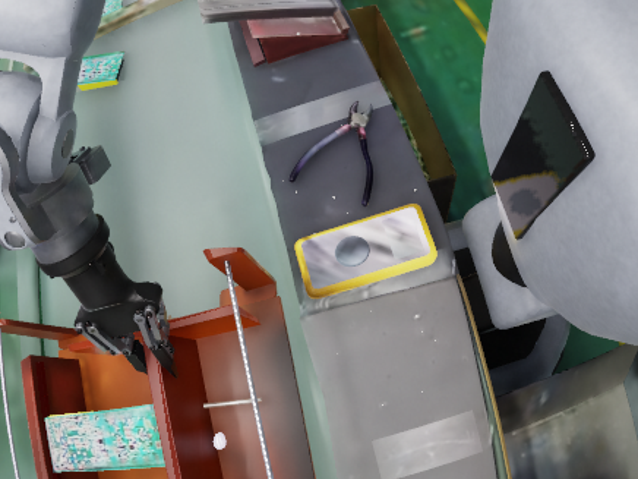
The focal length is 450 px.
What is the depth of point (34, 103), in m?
0.261
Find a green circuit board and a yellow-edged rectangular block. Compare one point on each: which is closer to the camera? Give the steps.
Green circuit board: at (135, 446), depth: about 43.9 cm
Yellow-edged rectangular block: at (375, 238), depth: about 55.0 cm
Compare the depths: 43.9 < 55.0
Answer: green circuit board
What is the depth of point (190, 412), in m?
0.486
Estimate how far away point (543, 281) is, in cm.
29.4
